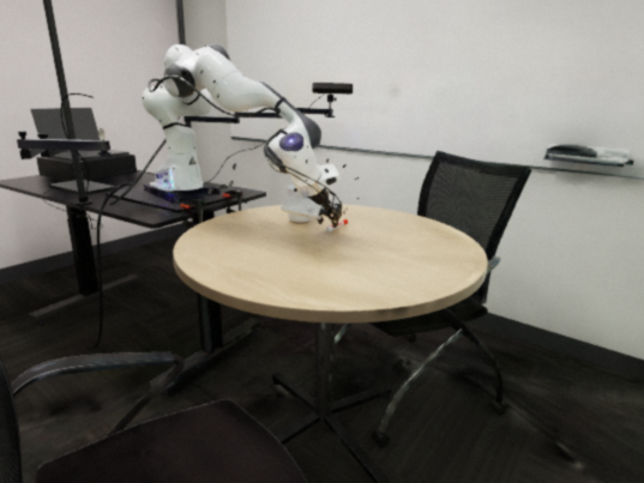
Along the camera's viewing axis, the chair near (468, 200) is 1.6 m out.
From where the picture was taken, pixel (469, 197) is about 1.6 m away.
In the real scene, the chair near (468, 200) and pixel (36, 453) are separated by 1.8 m, point to point.
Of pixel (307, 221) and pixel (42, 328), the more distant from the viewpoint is pixel (42, 328).
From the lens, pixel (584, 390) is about 1.8 m away.
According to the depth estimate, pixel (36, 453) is 1.4 m from the camera.
